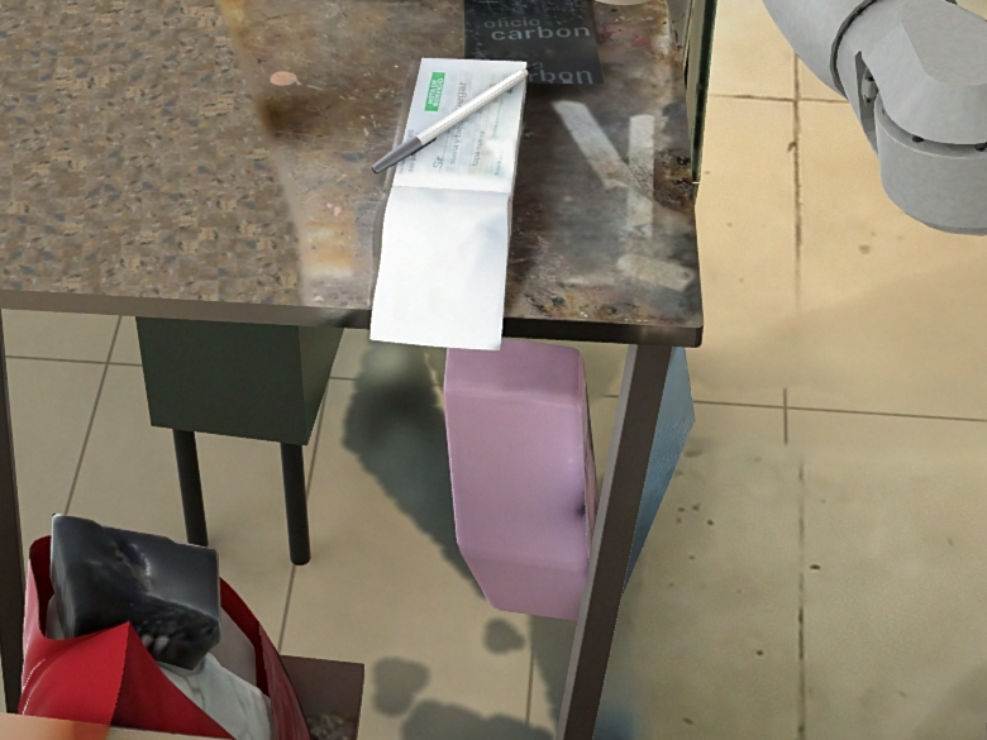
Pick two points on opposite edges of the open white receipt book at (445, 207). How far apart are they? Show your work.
Real span ≈ 9.9 cm
Endpoints: (388, 201), (512, 214)
Span in pixels = √((512 - 388)² + (214 - 201)²) = 125 px
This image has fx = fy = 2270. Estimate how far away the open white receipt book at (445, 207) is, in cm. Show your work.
Depth = focal length · real span / span in pixels = 2270 · 9.9 / 125 = 179.8 cm
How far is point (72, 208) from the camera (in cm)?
184.1
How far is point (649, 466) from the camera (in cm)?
221.5
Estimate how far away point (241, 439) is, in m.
3.159
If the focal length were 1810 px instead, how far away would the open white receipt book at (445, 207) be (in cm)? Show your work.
Depth = focal length · real span / span in pixels = 1810 · 9.9 / 125 = 143.4 cm
